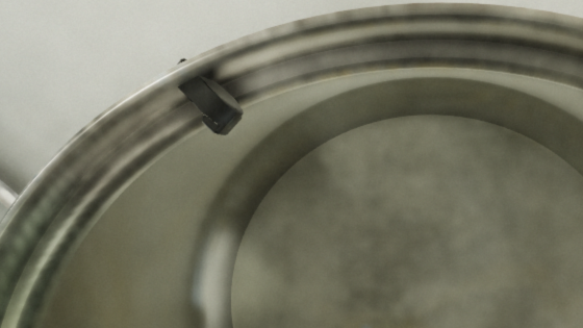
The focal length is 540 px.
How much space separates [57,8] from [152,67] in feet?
0.119

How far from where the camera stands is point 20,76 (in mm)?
204

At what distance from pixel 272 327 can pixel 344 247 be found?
40mm

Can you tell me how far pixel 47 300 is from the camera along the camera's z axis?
107 millimetres

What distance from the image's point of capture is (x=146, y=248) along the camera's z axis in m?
0.142

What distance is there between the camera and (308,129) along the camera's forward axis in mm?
173

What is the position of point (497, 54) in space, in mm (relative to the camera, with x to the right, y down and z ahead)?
(30, -16, 76)

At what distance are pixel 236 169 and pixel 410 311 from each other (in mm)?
75

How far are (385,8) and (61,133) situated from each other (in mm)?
159

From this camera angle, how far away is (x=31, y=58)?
0.202 m

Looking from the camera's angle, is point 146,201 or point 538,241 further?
point 538,241

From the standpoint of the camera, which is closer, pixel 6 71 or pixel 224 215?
pixel 224 215

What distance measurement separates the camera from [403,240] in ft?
0.568

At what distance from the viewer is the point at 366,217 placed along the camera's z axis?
17.5cm

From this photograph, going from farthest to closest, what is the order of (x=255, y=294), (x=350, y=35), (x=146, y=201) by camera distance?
(x=255, y=294)
(x=146, y=201)
(x=350, y=35)

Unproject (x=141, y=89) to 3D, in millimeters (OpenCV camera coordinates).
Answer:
(-21, -11, 84)

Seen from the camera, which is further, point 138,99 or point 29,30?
point 29,30

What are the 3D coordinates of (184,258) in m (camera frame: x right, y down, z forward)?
(-0.033, 0.030, 0.175)

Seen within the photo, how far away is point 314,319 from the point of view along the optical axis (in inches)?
7.28

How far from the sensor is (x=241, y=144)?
0.148 metres

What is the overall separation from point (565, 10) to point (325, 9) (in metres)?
0.074

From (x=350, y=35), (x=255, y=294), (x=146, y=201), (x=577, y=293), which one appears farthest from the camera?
(x=255, y=294)

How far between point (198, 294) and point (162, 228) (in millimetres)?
50
